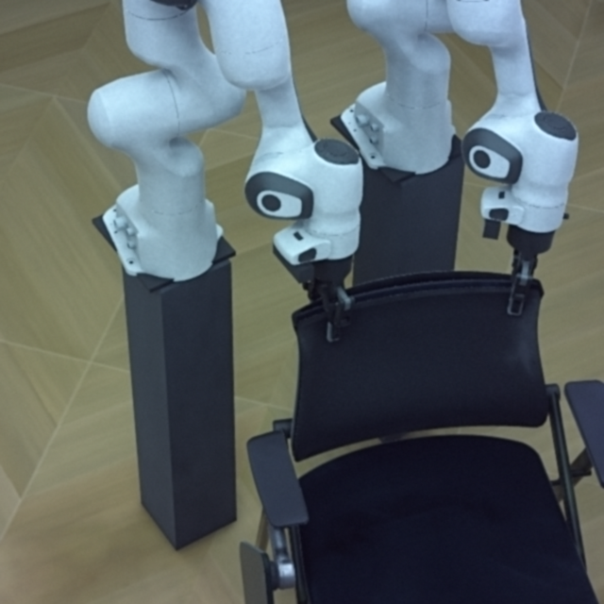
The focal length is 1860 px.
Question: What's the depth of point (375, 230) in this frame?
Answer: about 11.5 feet

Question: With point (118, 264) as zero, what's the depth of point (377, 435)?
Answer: about -3.4 feet

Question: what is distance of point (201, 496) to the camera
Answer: about 11.8 feet

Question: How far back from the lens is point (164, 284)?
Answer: about 10.3 feet

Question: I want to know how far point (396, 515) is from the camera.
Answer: about 10.3 feet

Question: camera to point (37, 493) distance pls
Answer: about 12.4 feet

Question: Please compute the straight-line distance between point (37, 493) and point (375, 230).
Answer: about 2.9 feet

